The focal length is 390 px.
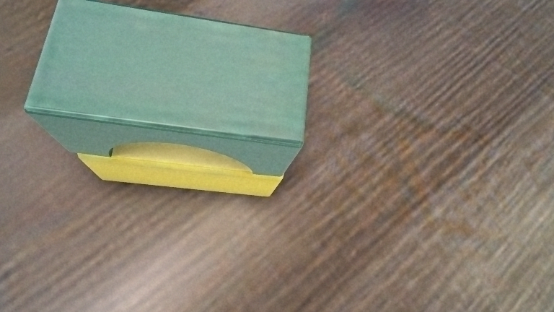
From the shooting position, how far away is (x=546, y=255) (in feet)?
0.517

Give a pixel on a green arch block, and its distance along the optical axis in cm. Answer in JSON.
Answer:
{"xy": [85, 71], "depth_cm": 8.6}

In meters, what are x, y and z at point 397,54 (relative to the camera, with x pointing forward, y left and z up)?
(0.174, -0.053, 0.045)

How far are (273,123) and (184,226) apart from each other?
6.6 centimetres

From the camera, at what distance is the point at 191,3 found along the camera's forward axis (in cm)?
16.5

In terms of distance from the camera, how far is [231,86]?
91 millimetres

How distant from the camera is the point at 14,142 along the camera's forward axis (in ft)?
0.451

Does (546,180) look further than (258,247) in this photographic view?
Yes

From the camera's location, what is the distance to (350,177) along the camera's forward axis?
154mm

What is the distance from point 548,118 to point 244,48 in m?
0.154

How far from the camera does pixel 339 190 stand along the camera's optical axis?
5.96 inches

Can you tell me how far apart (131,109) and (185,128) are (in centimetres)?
1.2

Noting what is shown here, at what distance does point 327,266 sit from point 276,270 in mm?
19

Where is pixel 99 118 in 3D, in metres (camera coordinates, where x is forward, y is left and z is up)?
(0.084, 0.038, 0.008)

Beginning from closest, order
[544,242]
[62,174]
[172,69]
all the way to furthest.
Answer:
1. [172,69]
2. [62,174]
3. [544,242]

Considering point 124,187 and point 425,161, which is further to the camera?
point 425,161

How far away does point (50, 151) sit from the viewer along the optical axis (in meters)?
0.138

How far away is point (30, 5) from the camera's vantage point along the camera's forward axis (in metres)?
0.153
